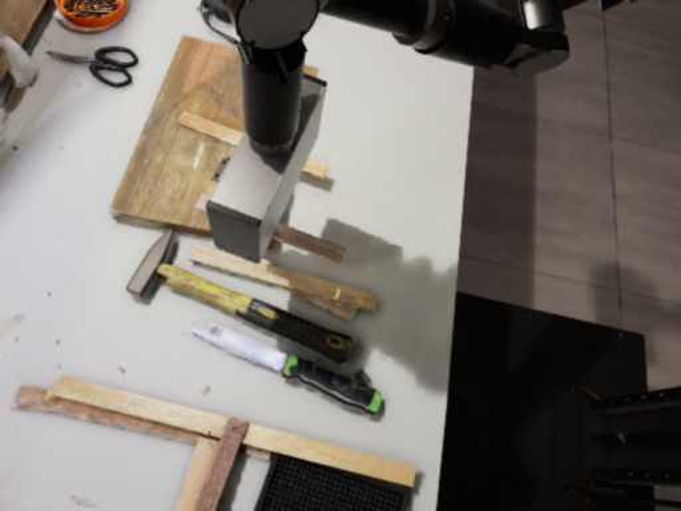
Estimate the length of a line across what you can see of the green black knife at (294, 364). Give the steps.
Actual size ≈ 22.4 cm
Endpoints: (195, 326), (381, 398)
Size in pixels = √((381 − 195)² + (398 − 326)²) = 199 px
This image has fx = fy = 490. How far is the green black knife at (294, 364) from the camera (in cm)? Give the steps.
Distance from the camera = focal length × actual size ÷ size in pixels = 490 × 22.4 ÷ 199 = 55.2 cm
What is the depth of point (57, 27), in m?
0.694
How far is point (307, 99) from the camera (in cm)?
42.2
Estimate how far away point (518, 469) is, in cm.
93.6
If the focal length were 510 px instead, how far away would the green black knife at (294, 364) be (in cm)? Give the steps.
Distance from the camera = focal length × actual size ÷ size in pixels = 510 × 22.4 ÷ 199 = 57.4 cm
